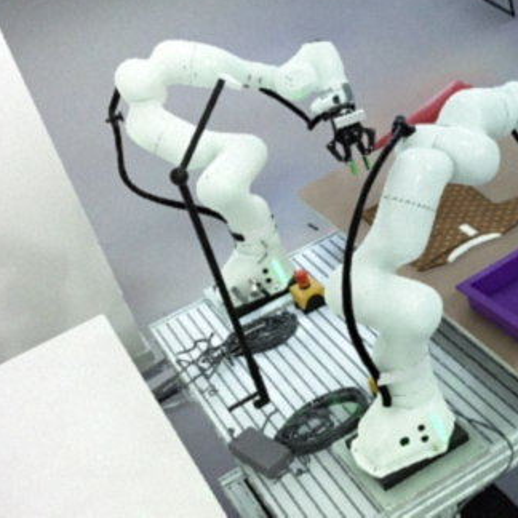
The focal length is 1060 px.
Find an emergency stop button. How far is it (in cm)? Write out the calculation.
Pixel: (314, 291)
Endpoints: (296, 271), (315, 309)
Span in pixels = √((315 - 296)² + (309 - 271)²) = 42 px
Actual span ≈ 11.1 cm
Distance = focal length · actual span / span in pixels = 1060 · 11.1 / 42 = 280.1 cm
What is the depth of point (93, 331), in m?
2.860
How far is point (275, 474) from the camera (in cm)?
223.5
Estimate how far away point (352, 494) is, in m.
2.139
